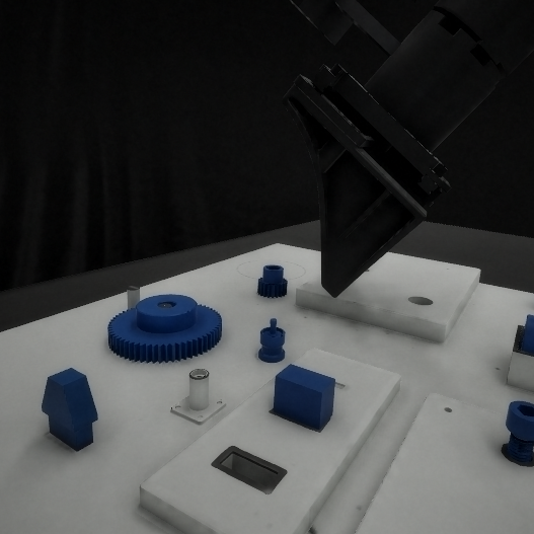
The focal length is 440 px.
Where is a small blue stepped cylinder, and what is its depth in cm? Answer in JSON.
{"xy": [269, 353], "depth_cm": 23.6}
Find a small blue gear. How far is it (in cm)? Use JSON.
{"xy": [272, 277], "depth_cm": 33.0}
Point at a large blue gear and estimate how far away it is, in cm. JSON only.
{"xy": [186, 329], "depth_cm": 24.6}
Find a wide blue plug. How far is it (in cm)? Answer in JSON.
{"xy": [296, 383], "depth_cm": 17.2}
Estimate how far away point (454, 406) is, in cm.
19.2
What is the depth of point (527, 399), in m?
0.22
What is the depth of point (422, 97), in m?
0.23
